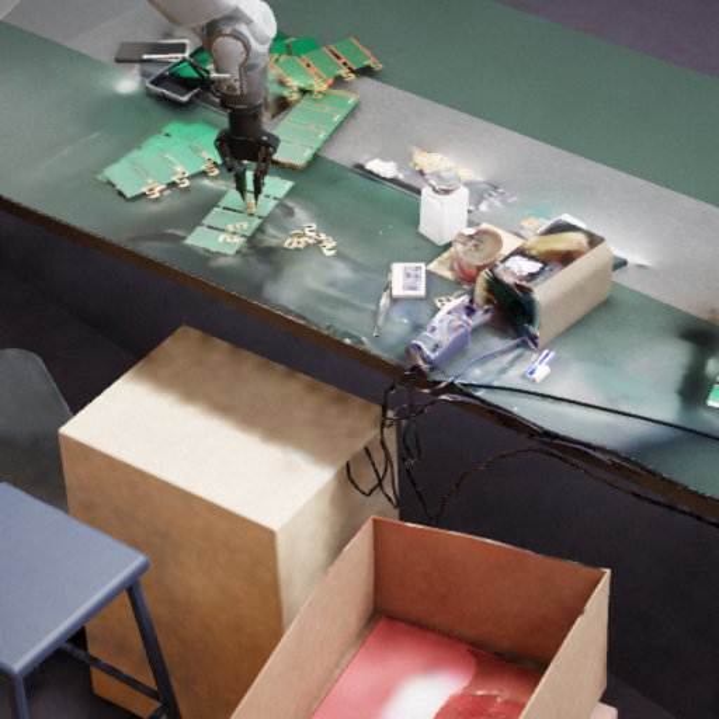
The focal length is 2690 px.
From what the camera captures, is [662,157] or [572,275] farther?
[662,157]

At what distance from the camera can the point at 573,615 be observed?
11.774 feet

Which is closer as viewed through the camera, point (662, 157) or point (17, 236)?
point (662, 157)

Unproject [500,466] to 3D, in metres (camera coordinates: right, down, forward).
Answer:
(0.241, 0.184, 4.600)

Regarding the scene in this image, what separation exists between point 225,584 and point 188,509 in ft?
0.427

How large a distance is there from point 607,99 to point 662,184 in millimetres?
241

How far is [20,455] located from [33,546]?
47.3 centimetres

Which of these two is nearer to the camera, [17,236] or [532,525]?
[532,525]

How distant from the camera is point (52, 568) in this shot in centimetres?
377.4

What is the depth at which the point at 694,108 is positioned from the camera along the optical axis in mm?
4106

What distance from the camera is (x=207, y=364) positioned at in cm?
397.8

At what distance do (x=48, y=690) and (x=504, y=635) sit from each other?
887 millimetres

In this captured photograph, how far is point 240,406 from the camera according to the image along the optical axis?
3.899 meters

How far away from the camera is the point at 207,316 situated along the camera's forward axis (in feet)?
16.265

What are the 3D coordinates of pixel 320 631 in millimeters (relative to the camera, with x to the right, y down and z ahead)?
(-52, 363, 3593)

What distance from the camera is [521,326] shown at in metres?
3.659

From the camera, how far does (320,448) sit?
150.36 inches
